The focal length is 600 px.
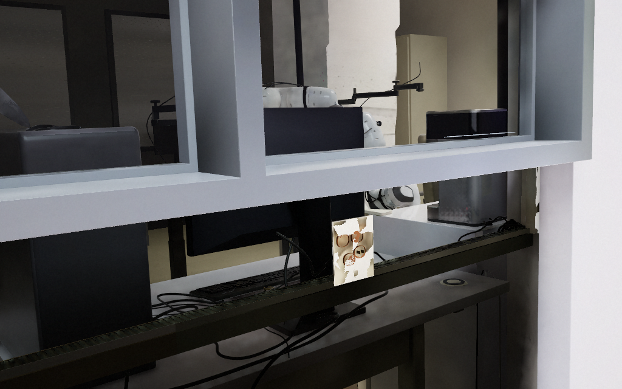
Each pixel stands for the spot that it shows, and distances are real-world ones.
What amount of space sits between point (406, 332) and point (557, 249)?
1.623 feet

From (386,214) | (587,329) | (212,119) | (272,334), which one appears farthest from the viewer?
(386,214)

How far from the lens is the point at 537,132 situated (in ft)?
5.254

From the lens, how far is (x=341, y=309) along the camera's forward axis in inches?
58.34

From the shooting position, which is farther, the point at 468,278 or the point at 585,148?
the point at 468,278

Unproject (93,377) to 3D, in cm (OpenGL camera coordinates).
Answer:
(-34.9, -29.3, -95.9)

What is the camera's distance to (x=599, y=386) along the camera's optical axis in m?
1.821

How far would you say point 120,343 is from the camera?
0.982m

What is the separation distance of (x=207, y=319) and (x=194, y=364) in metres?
0.194

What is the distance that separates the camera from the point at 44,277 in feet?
3.478

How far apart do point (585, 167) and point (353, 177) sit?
93.9 cm

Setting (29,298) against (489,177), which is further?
(489,177)

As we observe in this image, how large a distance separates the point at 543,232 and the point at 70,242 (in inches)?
50.16

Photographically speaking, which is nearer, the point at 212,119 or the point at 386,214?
the point at 212,119

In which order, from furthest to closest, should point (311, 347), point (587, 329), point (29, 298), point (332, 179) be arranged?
1. point (587, 329)
2. point (311, 347)
3. point (29, 298)
4. point (332, 179)

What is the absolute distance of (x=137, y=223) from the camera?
1.159 m

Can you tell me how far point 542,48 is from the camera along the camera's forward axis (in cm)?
156.6

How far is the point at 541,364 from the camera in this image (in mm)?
1767

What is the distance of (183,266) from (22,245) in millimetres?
2326

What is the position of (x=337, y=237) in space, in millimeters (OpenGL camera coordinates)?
(55, -89, -1246)

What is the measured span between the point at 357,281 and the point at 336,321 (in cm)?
17.0

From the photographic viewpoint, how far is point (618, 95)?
1.757m

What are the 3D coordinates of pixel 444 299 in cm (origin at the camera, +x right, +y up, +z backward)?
(35.4, -27.7, -157.8)
